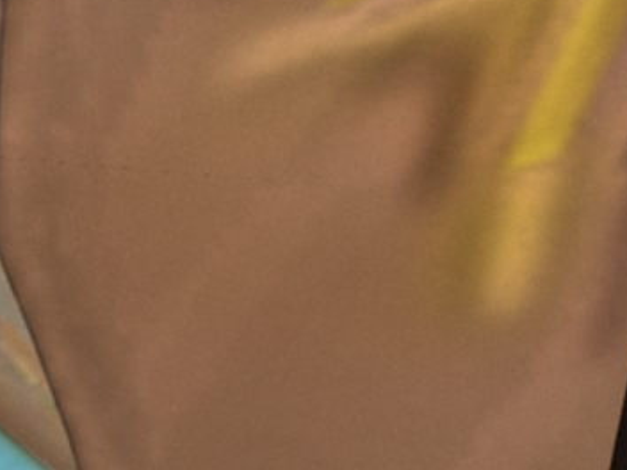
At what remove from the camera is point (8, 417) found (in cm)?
29.4

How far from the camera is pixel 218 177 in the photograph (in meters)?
0.072

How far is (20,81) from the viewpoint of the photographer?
71 millimetres

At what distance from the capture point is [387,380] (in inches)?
2.95

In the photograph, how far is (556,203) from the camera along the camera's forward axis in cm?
7.2

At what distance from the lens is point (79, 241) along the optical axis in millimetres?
74

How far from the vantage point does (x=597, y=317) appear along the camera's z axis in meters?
0.073

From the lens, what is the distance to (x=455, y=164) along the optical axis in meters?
0.072

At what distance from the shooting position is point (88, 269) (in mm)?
74
